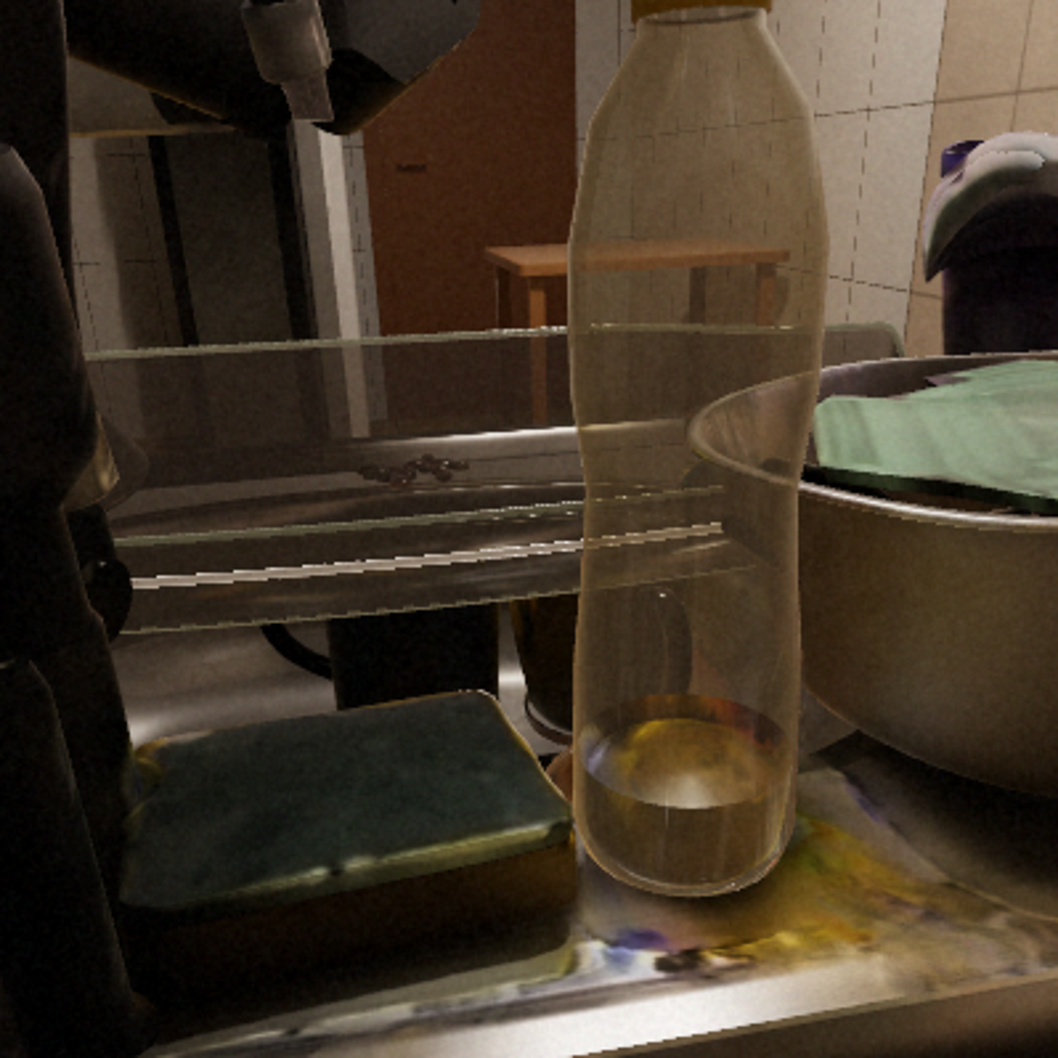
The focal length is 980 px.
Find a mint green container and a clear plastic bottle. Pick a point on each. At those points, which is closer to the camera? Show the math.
Mint green container: at (1040, 420), depth ≈ 30.7 cm
Clear plastic bottle: at (696, 449), depth ≈ 20.7 cm
Compare the depths: 20.7 < 30.7
Closer to the camera: clear plastic bottle
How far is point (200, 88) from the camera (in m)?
0.508
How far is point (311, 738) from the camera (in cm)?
28.7
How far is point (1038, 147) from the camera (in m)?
0.514
